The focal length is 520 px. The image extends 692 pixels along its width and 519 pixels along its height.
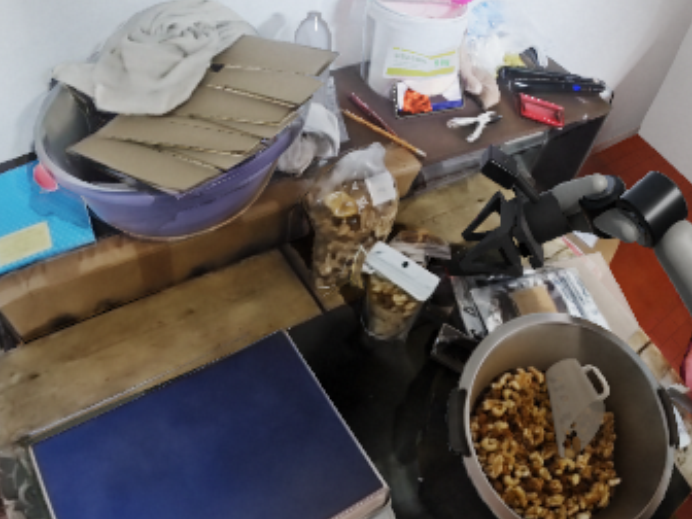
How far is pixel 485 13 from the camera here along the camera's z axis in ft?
3.513

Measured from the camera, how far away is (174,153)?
1.964 ft

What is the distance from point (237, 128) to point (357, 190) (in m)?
0.201

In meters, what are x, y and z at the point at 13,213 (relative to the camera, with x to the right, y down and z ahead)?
(-0.510, -0.073, 0.688)

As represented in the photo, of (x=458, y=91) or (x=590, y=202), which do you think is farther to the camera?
(x=458, y=91)

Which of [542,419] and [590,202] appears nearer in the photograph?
[590,202]

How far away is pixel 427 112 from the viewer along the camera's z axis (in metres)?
0.955

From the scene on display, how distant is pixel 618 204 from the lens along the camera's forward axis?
19.63 inches

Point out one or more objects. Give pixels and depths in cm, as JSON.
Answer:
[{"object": "weighing scale", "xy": [262, 474], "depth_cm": 49.6}, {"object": "standing nut packet", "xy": [394, 287], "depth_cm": 68.4}]

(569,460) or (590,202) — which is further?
(569,460)

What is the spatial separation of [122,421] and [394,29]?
748 millimetres

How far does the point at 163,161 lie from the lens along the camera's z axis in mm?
590

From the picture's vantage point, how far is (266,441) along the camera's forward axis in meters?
0.518

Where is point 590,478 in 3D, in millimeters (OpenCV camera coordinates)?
(315, 275, 577)

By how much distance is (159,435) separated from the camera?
50.6 centimetres

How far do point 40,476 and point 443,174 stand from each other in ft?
3.317

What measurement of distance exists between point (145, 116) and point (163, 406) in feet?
1.303

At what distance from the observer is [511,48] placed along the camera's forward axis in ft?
3.575
